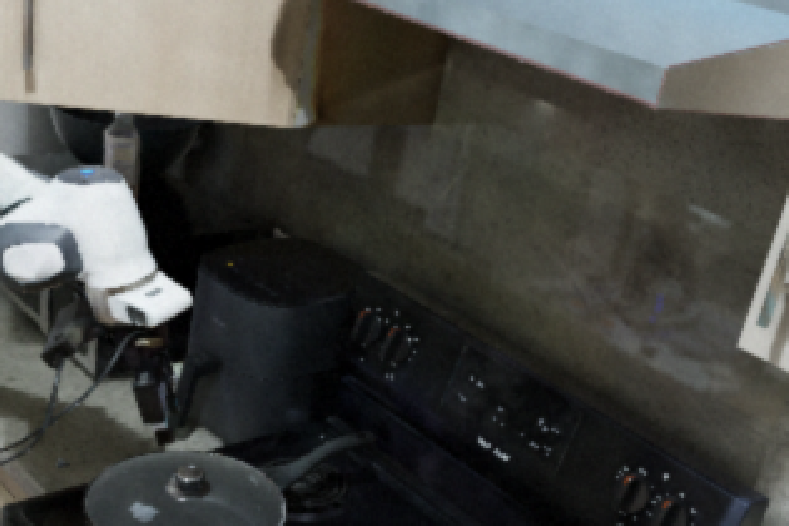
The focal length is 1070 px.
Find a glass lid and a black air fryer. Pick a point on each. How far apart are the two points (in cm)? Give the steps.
Glass lid: at (249, 504), depth: about 144.1 cm
Black air fryer: at (274, 284), depth: about 176.2 cm
Offset across the image: about 32.5 cm
Depth offset = 176.2 - 144.1 = 32.1 cm
Straight-line distance = sqrt(offset across the image^2 + depth offset^2) = sqrt(32.5^2 + 32.1^2) = 45.7 cm
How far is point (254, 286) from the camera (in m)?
1.743
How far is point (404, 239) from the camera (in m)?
1.828
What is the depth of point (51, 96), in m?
1.391
